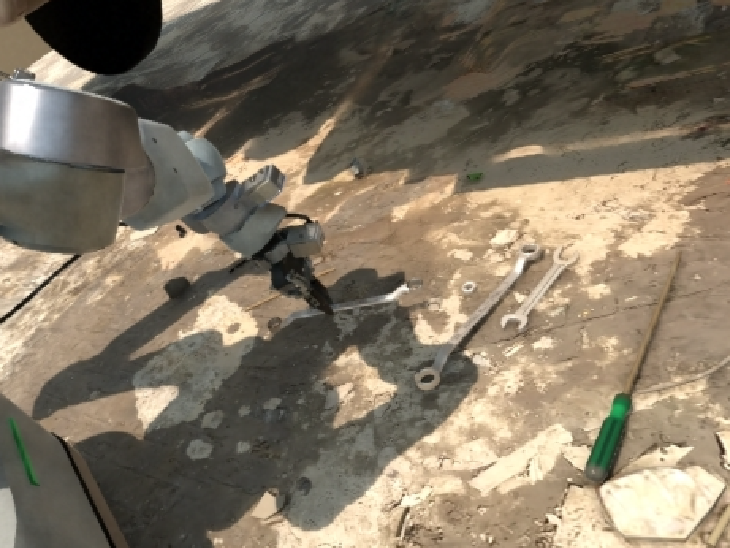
Between the silver ring wrench seen at (x=485, y=306) and the point at (x=5, y=238), what's closest to the camera? -> The point at (x=5, y=238)
Say whether the point at (x=344, y=62) sits closer to the lens than the green handled screwdriver seen at (x=613, y=428) does. (Y/N) -> N
The point at (x=26, y=97) or the point at (x=192, y=122): which one is nearer the camera? -> The point at (x=26, y=97)
Measure the point at (x=653, y=409) to the green handled screwdriver seen at (x=613, y=428), straight line. -> ~5.7 centimetres
Tell me which of the point at (x=515, y=29) and the point at (x=498, y=129) sits nearer to the lens. -> The point at (x=498, y=129)
The point at (x=653, y=409) — depth? -> ~64.9 centimetres
